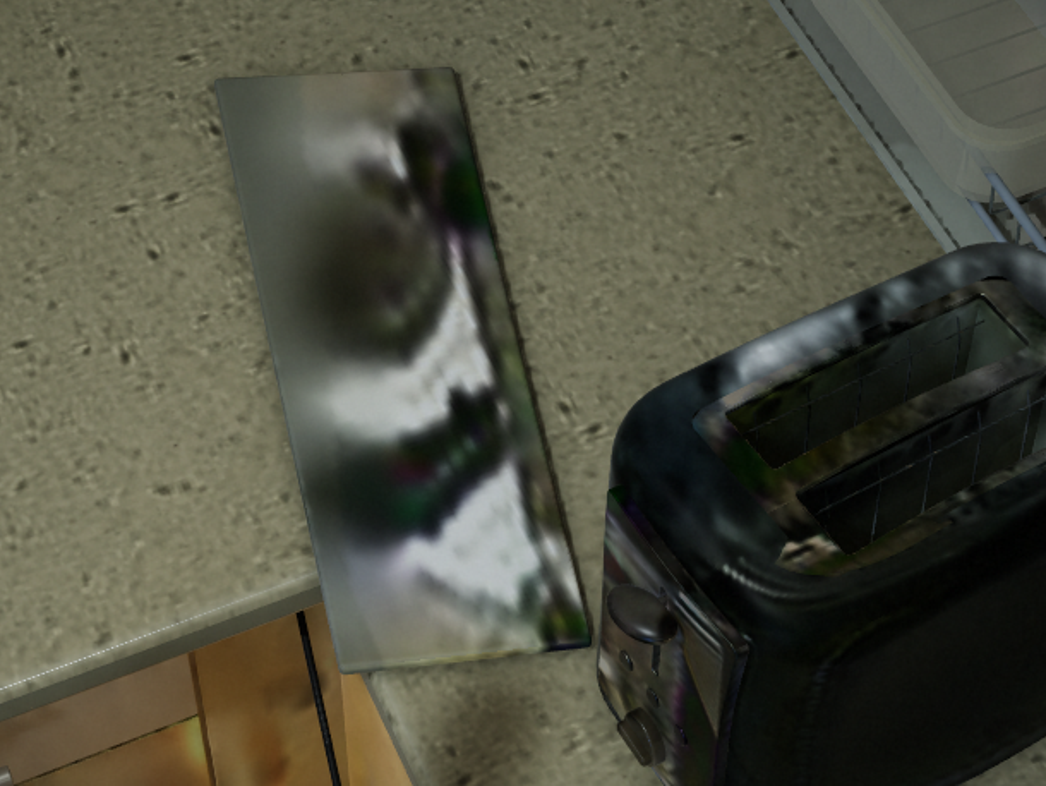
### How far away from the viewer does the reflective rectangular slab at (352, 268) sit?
About 5 ft.

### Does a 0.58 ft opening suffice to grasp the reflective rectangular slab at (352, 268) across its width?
Yes.

